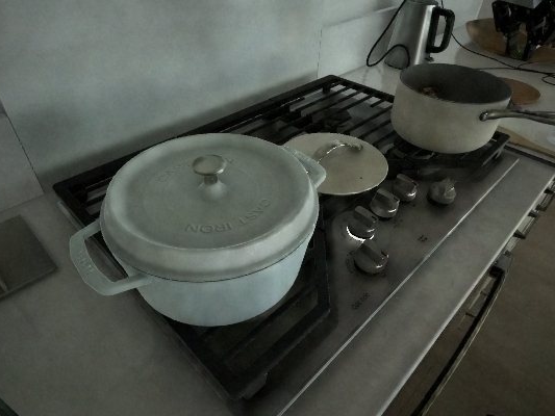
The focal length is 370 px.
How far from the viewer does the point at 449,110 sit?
2.099ft

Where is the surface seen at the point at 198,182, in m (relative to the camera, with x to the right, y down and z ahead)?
(-0.093, -0.030, 0.428)

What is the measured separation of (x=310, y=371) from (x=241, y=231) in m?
0.188

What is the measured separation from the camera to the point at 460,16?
5.216 feet

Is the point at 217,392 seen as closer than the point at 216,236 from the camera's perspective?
No

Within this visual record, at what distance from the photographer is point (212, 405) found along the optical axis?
0.396m

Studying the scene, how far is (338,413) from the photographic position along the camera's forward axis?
394 mm

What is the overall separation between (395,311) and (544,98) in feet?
3.034

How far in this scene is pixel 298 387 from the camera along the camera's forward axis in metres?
0.408

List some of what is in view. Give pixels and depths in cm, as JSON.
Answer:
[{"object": "hob grate", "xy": [299, 93], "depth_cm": 92.6}, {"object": "light blue pot", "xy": [170, 294], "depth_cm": 35.6}, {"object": "cream pot", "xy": [426, 115], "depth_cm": 66.5}, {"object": "dutch oven lid", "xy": [259, 200], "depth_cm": 40.6}]

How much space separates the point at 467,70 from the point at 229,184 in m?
0.614

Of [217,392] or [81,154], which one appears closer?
[217,392]

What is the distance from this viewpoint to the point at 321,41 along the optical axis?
101.5 cm

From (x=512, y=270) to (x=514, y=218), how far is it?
4.554ft

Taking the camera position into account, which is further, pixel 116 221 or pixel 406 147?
pixel 406 147

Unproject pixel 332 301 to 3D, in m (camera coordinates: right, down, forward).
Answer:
(0.073, 0.125, 0.495)

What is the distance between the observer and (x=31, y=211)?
2.061 feet

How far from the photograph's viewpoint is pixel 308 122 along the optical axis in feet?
2.746
